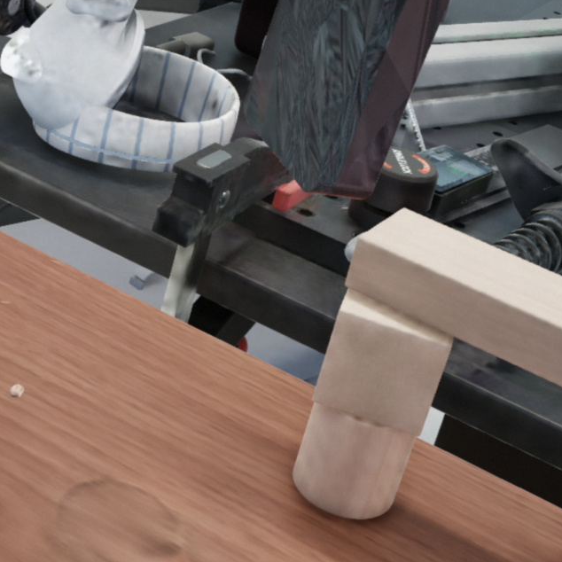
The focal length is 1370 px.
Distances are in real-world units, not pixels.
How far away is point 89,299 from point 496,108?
0.344m

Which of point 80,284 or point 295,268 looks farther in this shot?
point 295,268

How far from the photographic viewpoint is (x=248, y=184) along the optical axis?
53.8 centimetres

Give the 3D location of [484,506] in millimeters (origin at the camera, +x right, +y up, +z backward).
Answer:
(57, -64, -388)

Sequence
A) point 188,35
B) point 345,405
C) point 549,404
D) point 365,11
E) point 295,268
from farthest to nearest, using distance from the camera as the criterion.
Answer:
point 188,35 > point 295,268 > point 549,404 > point 345,405 > point 365,11

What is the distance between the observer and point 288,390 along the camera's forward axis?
16.36 inches

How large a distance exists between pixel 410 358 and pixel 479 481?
72 mm

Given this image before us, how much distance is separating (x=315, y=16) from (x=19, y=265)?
30.9 centimetres

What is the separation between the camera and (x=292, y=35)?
0.495 ft

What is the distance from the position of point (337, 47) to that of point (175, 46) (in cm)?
59.0

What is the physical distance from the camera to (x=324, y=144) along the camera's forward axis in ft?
0.468

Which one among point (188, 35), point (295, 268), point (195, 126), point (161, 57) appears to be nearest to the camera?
point (295, 268)

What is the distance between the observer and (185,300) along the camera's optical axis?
20.89 inches

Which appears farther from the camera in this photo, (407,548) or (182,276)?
(182,276)

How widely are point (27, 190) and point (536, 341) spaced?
11.42 inches

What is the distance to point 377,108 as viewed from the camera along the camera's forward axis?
0.464 ft

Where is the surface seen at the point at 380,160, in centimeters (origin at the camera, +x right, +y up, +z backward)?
(1.1, 1.3, -14.5)

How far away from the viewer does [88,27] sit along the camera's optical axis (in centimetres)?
57.4

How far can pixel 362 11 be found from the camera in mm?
138

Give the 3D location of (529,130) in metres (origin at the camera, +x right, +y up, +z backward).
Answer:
(0.127, 0.077, -0.703)

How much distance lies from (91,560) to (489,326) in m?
0.111

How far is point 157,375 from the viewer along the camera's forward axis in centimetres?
40.5

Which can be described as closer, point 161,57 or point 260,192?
point 260,192
